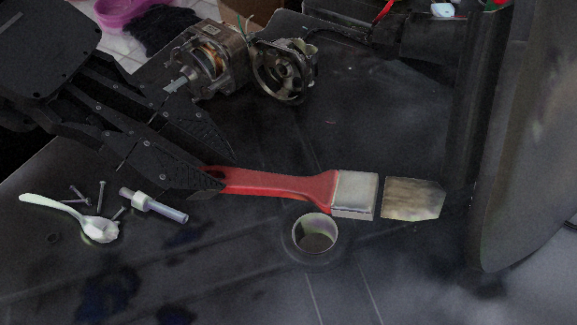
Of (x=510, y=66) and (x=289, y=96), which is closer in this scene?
(x=510, y=66)

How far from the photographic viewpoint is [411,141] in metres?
0.492

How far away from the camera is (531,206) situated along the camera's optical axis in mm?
341

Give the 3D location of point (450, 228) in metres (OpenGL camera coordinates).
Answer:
(0.174, -0.071, -0.417)

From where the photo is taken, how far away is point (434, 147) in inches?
19.07

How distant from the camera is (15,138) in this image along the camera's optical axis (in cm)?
88.0

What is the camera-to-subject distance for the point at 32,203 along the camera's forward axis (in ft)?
1.583

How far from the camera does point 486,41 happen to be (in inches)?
9.60

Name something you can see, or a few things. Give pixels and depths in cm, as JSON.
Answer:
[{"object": "red paintbrush", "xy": [338, 201], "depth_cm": 32.1}, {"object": "spoon", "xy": [86, 223], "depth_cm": 45.5}]

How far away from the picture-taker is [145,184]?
323 millimetres

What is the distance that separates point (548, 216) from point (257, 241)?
0.953 ft

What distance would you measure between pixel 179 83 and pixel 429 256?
13.88 inches

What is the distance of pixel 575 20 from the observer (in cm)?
27.0

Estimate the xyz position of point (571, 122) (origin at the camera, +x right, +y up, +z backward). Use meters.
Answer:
(0.242, 0.034, -0.320)

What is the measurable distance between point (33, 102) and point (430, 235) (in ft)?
1.165

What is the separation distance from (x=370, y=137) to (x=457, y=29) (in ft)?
0.588

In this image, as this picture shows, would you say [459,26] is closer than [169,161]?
No
